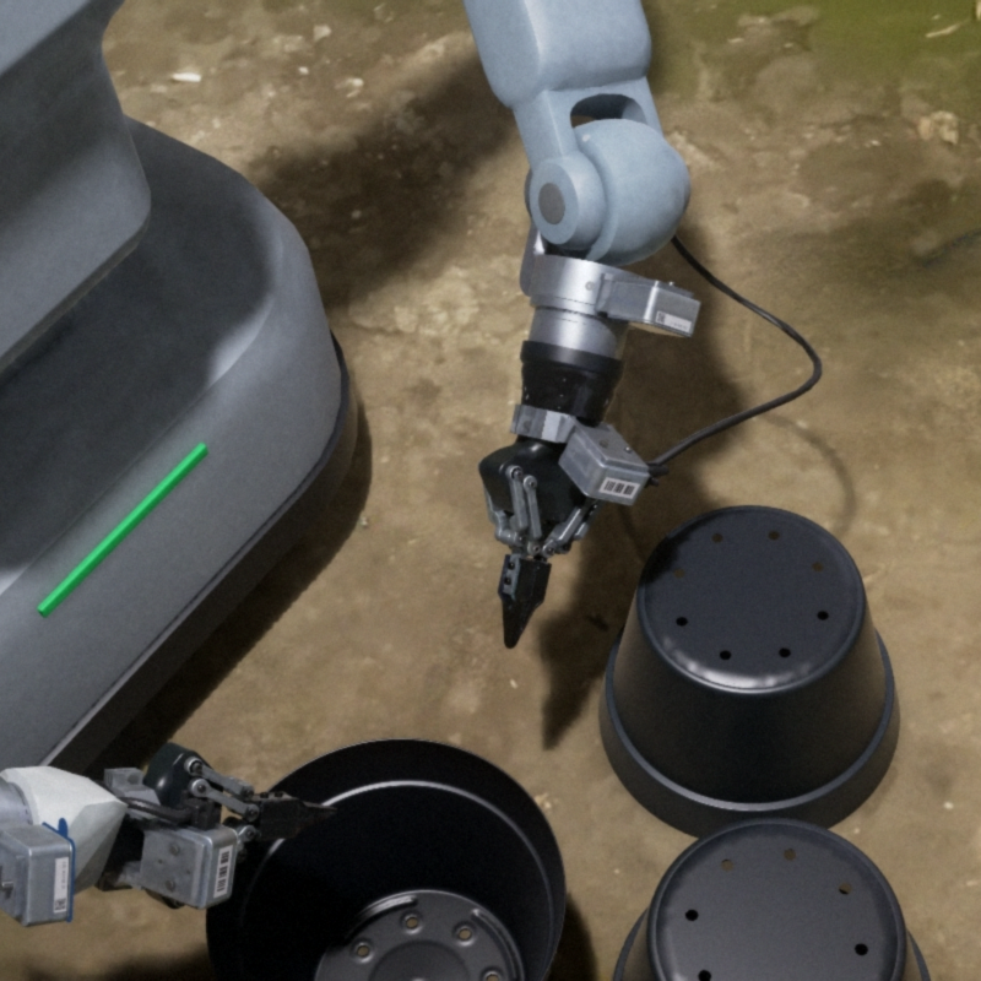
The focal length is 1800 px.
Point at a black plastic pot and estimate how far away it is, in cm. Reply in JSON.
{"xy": [800, 726], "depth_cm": 119.9}
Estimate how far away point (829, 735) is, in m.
1.220
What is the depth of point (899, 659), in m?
1.356
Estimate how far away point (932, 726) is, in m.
1.320
